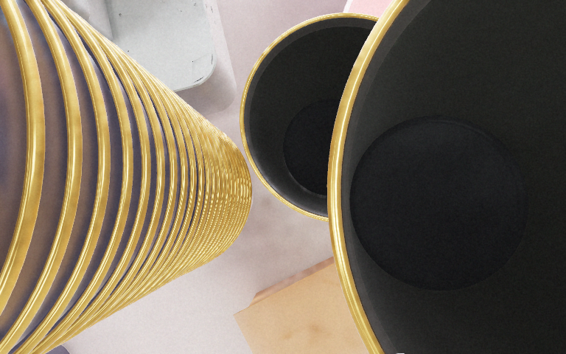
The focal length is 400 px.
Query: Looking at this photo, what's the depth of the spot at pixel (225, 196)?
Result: about 468 millimeters
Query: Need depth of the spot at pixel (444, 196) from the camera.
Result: about 407 millimeters
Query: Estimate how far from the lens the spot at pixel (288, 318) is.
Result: about 699 millimeters
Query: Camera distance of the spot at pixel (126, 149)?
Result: about 210 millimeters
